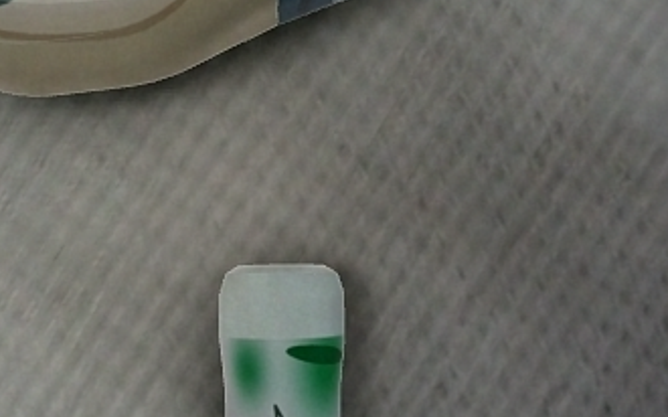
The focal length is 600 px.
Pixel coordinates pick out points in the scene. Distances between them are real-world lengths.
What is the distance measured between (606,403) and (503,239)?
2.43 inches

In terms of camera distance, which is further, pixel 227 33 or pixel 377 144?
pixel 377 144

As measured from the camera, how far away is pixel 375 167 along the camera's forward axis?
0.198 metres

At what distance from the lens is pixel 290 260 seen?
192mm

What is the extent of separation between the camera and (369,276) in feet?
0.635

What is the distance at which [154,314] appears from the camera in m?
0.187

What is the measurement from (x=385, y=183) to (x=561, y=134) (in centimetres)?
6.0

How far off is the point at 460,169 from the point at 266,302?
3.31 inches

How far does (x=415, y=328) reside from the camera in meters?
0.193

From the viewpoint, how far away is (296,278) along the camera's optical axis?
15.6 cm

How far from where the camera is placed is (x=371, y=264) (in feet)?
0.637

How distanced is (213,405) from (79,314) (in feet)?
0.172

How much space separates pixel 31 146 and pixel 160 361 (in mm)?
82

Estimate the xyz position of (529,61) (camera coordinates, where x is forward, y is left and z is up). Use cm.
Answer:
(20.7, -6.4, 4.8)

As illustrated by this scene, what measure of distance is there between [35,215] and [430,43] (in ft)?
0.467

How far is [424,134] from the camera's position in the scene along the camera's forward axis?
0.201m

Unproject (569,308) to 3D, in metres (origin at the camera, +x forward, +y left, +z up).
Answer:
(0.198, -0.076, -0.033)

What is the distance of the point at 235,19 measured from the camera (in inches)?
6.60

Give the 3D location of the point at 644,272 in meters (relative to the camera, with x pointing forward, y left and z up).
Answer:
(0.201, -0.100, -0.021)
